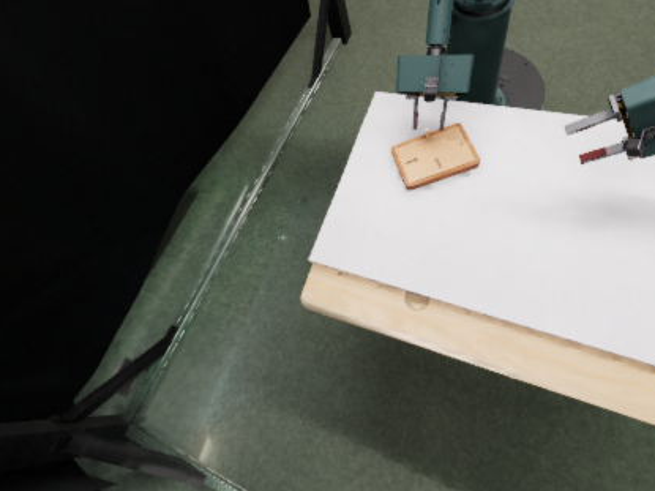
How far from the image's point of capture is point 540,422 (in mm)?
1149

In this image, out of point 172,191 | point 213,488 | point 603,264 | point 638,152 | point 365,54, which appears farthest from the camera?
point 365,54

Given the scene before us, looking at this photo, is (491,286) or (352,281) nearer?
(491,286)

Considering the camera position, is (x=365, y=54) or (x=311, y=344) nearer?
(x=311, y=344)

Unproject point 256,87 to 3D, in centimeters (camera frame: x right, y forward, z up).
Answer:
(-34.2, 174.1, 76.1)

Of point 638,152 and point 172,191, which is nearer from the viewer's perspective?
point 638,152

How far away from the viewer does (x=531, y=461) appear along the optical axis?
1.12m

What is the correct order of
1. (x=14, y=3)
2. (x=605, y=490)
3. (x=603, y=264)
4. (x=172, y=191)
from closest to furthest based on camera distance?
(x=603, y=264), (x=14, y=3), (x=605, y=490), (x=172, y=191)

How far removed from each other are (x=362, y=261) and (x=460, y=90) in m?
0.42

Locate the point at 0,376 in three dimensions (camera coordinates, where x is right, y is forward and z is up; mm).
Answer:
(-982, 1129, -390)

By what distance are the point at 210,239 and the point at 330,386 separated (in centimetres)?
82.0

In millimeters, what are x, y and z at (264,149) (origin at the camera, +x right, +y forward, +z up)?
(-308, 1776, 472)

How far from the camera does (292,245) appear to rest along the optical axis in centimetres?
155.6

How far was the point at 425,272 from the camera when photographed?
2.581 feet

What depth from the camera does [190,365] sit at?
4.849 ft

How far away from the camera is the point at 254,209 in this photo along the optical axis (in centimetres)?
166.6

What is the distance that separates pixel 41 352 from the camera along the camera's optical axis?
3.983 feet

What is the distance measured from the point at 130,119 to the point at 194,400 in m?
1.05

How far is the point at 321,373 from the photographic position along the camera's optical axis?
135.0 centimetres

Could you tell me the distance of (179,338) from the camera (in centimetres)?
150.7

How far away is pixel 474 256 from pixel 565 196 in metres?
0.23

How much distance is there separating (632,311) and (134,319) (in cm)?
167.6

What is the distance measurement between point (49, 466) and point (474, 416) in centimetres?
138.6
